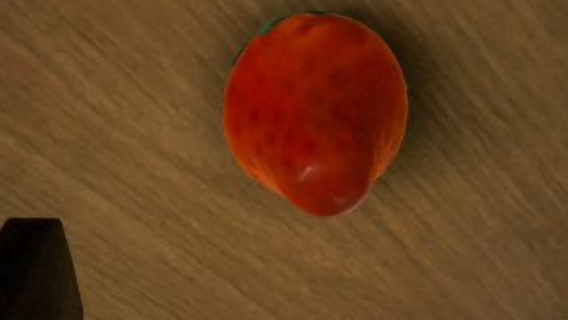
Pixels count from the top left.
measured depth of the red strawberry toy at column 333, row 80 = 13.1 centimeters
the point at column 77, row 88 camera distance = 16.8 centimeters
the point at column 420, row 23 depth value = 15.6 centimeters
the point at column 394, row 183 z distance from camera = 18.2 centimeters
the point at column 421, row 143 camera range = 17.5 centimeters
farther one between the point at column 109, row 228 and the point at column 477, row 101 = the point at column 109, row 228
the point at column 28, row 208 depth (from camera) = 19.0 centimeters
Euclidean distance the red strawberry toy at column 333, row 80 to the point at column 394, row 183 = 6.0 centimeters
